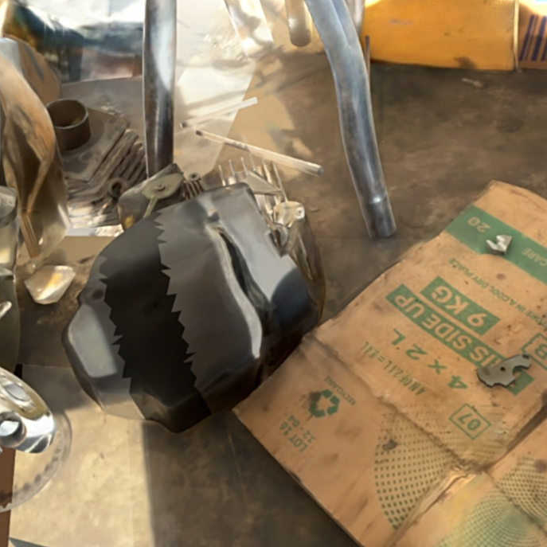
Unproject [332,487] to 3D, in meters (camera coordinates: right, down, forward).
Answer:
(0.064, 0.232, 0.725)

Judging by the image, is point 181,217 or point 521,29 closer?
point 181,217

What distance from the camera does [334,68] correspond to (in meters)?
0.871

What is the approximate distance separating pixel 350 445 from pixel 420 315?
0.634ft

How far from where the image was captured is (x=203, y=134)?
1144mm

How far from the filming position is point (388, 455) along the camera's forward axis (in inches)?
28.63

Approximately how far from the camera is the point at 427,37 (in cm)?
126.4

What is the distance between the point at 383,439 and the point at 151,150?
2.150 ft

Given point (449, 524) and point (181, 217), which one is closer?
point (449, 524)

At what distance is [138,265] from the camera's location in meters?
0.811

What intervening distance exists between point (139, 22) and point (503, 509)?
3.502ft

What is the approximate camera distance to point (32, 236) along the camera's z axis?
107.6 centimetres

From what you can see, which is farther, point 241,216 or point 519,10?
point 519,10

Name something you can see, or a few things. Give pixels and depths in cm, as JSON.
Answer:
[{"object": "grey metal tube", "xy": [157, 32], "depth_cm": 99.9}, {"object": "thin straight rod", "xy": [258, 151], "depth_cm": 106.4}, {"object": "curved brown sheet", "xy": [27, 138], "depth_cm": 95.6}, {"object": "bulky black cover", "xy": [148, 341], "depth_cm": 79.7}]

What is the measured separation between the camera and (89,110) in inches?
47.94

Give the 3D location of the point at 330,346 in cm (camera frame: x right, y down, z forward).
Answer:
(7.0, 9.0, 82.5)

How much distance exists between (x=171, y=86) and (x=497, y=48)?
59.0 centimetres

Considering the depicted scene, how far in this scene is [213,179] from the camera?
1.063 meters
